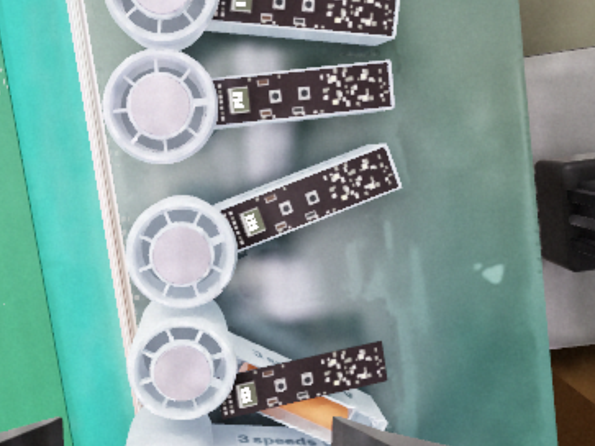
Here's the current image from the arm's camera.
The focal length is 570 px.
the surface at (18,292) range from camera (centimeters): 34.1
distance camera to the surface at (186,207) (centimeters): 28.2
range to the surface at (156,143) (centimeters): 29.5
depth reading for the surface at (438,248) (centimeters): 36.2
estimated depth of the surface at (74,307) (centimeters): 34.4
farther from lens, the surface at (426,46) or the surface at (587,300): surface at (587,300)
